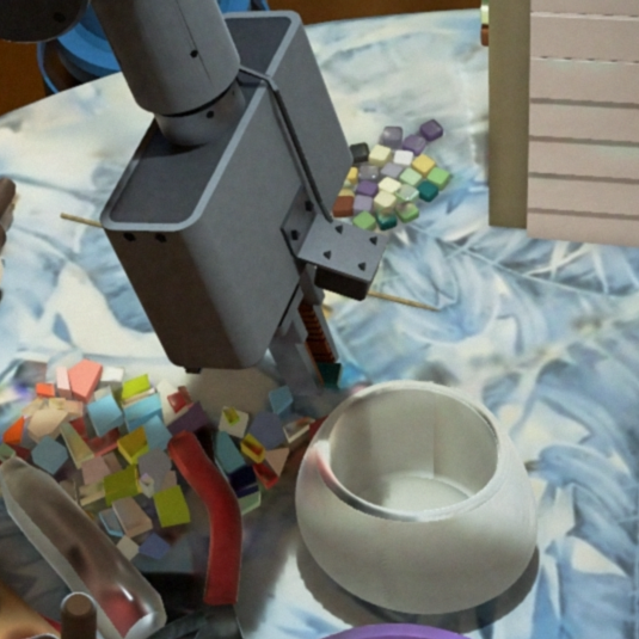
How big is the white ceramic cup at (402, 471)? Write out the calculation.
True size: about 11.6 cm
Edges: (370, 385), (454, 611)
Apparent size = sqrt((454 - 370)^2 + (611 - 385)^2) = 241 px
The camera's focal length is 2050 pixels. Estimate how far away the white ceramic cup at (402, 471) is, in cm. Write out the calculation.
Distance from the camera = focal length * true size / apparent size = 2050 * 11.6 / 241 = 98.7 cm
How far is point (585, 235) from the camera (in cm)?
114.3
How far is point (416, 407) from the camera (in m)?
1.006
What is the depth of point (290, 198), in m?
0.885
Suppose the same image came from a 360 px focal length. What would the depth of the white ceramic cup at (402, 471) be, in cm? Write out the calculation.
Distance from the camera = focal length * true size / apparent size = 360 * 11.6 / 241 = 17.3 cm
